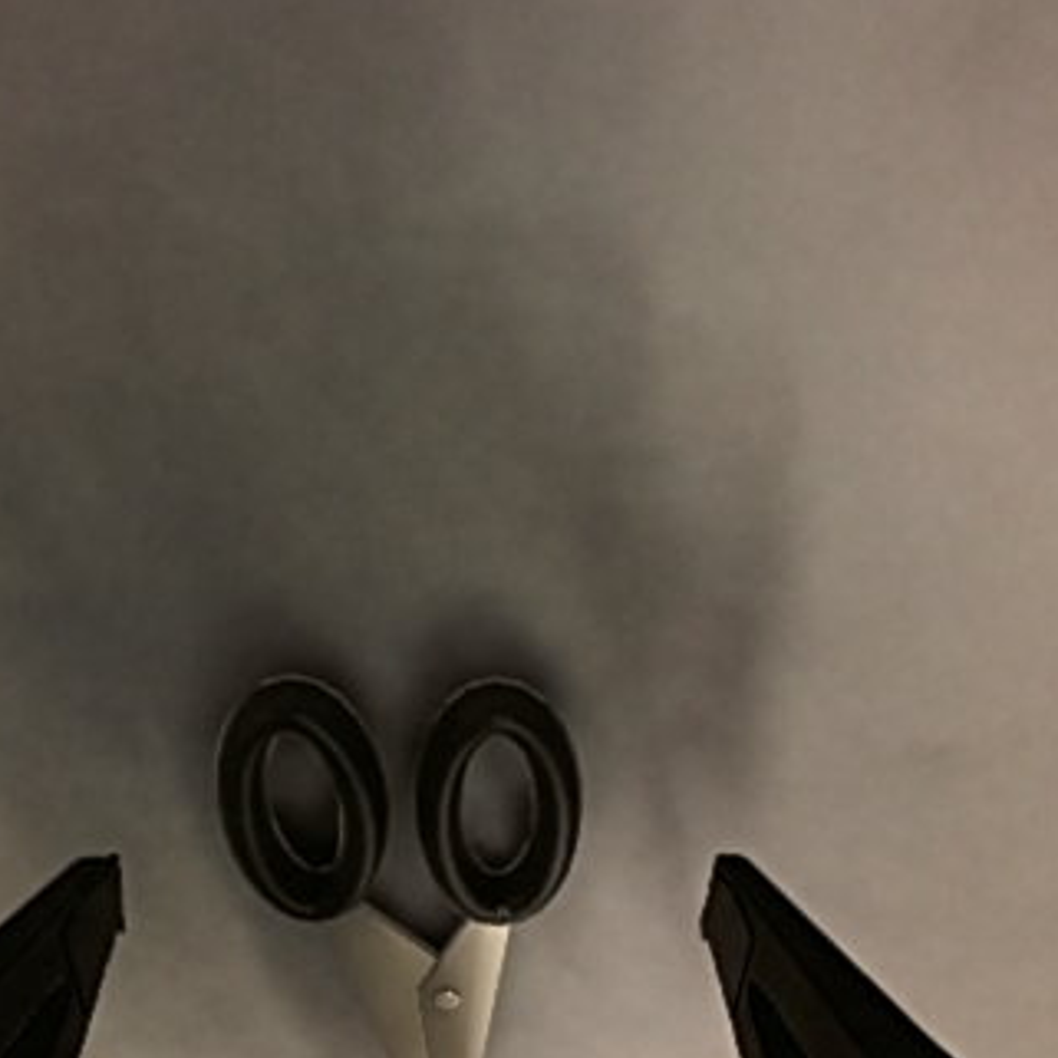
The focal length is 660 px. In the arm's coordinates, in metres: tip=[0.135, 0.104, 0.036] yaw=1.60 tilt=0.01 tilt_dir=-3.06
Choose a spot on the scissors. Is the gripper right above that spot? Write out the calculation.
Scissors: pixel (420, 1010)
Where the gripper would land: (416, 806)
Error right in the image ≈ 0.000 m
Error up in the image ≈ -0.061 m
Image right, in the arm's axes = (cos(yaw), sin(yaw)) = (cos(1.60), sin(1.60)) = (-0.029, 1.000)
Image up, in the arm's axes = (-sin(yaw), cos(yaw)) = (-1.000, -0.029)
Move = error right · image right + error up · image up = 0.000 · (-0.029, 1.000) + (-0.061) · (-1.000, -0.029) = (0.061, 0.002) m
New position = tip + move = (0.135, 0.104) + (0.061, 0.002) = (0.196, 0.106) m
Distance to move = √(0.061² + 0.002²) = 0.061 m
Lined up (within 0.02 m)? 0.061 ≥ 0.02, so no
